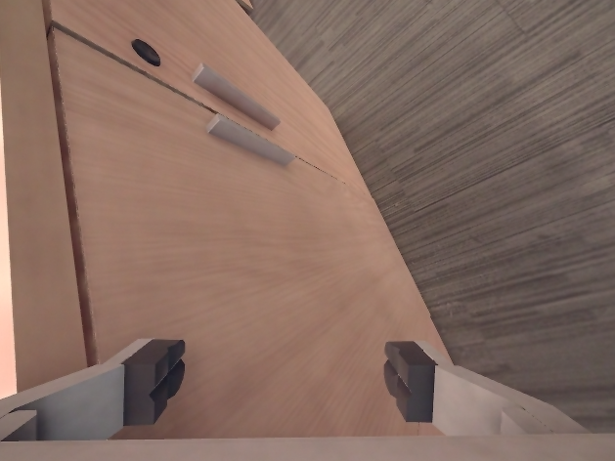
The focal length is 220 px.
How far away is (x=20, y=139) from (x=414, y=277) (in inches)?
35.89

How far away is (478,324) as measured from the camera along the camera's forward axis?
71.7cm

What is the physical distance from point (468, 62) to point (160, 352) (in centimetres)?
107.6

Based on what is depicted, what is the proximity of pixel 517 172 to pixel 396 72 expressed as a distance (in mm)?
556

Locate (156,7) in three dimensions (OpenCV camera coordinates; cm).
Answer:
(-16.5, -24.4, 24.2)

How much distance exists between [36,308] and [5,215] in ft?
0.142

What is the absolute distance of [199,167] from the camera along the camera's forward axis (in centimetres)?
19.2

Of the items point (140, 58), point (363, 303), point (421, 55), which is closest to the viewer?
point (140, 58)

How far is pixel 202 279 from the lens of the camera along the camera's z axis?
14.9 centimetres

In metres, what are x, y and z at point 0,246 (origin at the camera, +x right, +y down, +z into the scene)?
(-0.137, 0.007, 0.099)

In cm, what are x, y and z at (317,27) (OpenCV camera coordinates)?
(4.6, -95.4, 104.1)

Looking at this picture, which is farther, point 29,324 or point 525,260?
point 525,260

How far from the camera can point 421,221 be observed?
2.640 ft

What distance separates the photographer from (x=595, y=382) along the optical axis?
0.589m

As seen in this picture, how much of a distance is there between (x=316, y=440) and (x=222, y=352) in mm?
127

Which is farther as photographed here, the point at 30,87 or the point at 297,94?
the point at 297,94

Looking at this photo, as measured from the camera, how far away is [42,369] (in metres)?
0.081

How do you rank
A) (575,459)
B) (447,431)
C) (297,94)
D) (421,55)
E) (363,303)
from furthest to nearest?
(421,55)
(297,94)
(363,303)
(447,431)
(575,459)

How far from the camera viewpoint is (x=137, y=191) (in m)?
0.140

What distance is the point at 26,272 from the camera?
0.289 feet

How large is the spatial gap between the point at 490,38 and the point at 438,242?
0.677 metres

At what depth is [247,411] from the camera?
13.5 cm

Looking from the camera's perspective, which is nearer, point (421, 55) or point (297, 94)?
point (297, 94)
